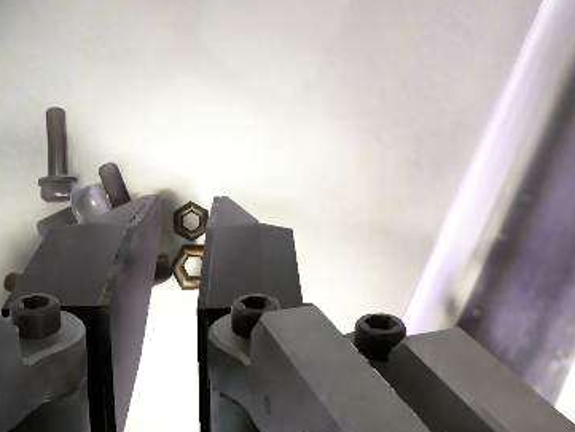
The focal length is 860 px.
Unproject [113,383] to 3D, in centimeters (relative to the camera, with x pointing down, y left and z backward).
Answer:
(2.0, 2.1, -10.2)

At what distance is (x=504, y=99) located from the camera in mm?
172

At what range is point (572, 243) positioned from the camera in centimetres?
16.0

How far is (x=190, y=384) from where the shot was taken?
0.551ft

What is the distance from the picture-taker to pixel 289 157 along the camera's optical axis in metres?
0.169

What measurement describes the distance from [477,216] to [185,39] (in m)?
0.067

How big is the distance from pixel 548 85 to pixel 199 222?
0.243ft

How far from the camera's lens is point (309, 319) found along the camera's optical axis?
0.079 metres

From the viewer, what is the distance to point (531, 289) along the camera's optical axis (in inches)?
6.41

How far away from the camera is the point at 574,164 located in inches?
6.52

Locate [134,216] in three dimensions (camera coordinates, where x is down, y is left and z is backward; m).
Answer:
(0.000, 0.023, -0.131)

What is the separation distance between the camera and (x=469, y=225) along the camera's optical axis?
0.563ft

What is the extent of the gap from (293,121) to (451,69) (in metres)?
0.033

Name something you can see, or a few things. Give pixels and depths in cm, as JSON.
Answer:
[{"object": "tiny screw", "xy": [121, 192], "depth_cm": 16.4}, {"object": "tiny nut", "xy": [177, 222], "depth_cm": 16.5}]

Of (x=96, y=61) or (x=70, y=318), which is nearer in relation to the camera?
(x=70, y=318)

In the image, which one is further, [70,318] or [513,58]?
[513,58]

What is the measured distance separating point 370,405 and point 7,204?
0.391 feet
